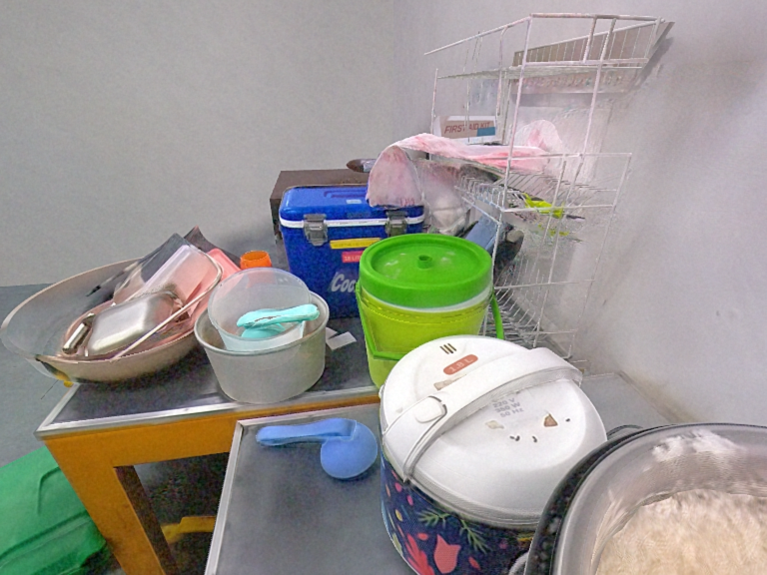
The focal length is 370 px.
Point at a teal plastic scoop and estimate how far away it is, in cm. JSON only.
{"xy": [289, 316], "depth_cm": 60.8}
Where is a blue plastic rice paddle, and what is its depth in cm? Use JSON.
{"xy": [359, 454], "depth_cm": 56.3}
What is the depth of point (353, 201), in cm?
84.7
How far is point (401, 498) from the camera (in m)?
0.405
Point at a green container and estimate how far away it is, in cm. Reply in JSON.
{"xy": [429, 275], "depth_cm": 57.9}
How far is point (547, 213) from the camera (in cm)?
64.2
